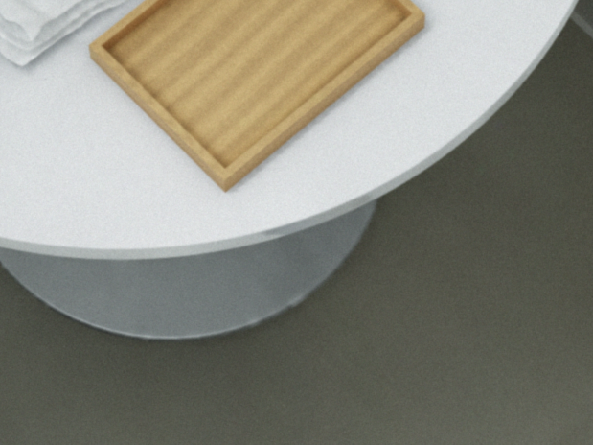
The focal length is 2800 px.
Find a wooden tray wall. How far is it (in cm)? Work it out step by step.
Location: (295, 122)
Endpoints: (219, 185), (422, 17)
Apparent size = sqrt((422 - 219)^2 + (185 - 17)^2) = 264 px
Actual size: about 24.1 cm
Depth = focal length * actual size / apparent size = 2800 * 24.1 / 264 = 255.6 cm
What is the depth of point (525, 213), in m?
3.252
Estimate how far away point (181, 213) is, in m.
2.437
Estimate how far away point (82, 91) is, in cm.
248.7
